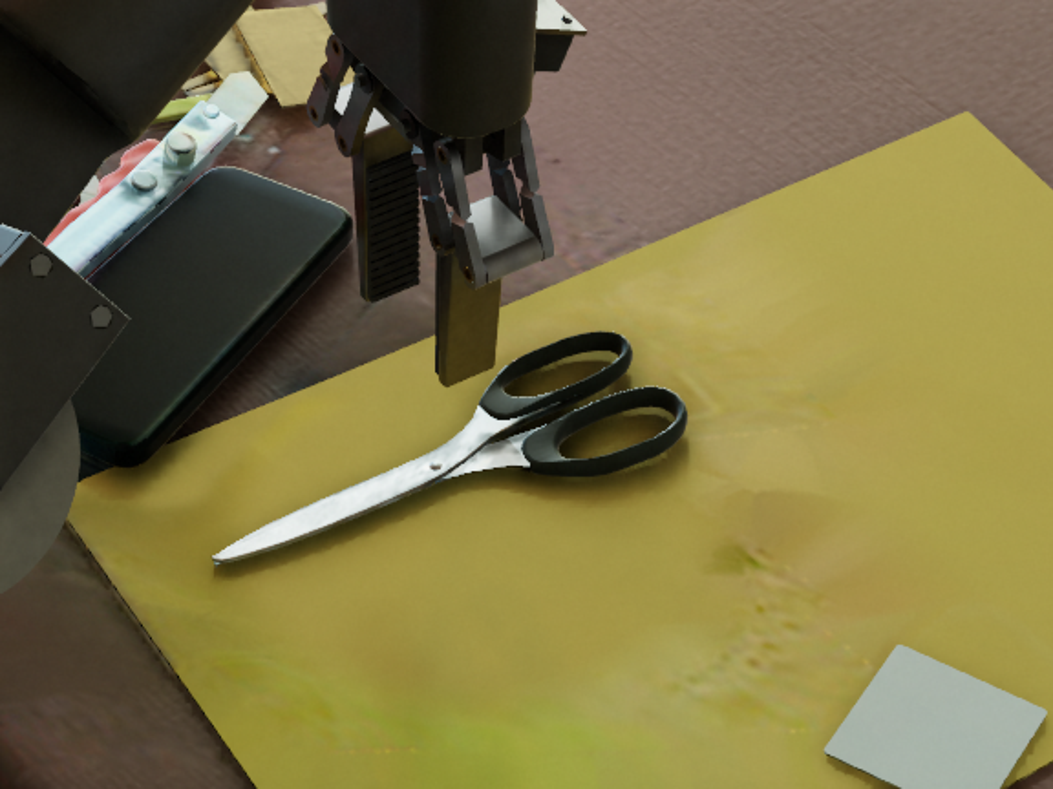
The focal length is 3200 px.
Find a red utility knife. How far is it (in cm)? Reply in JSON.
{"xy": [97, 234], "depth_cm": 126.4}
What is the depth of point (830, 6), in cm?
144.0
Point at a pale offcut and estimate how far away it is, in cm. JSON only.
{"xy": [898, 742], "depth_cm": 112.3}
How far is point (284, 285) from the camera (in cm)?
125.7
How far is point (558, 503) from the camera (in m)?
1.199
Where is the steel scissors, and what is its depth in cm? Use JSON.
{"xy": [520, 411], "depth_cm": 122.1}
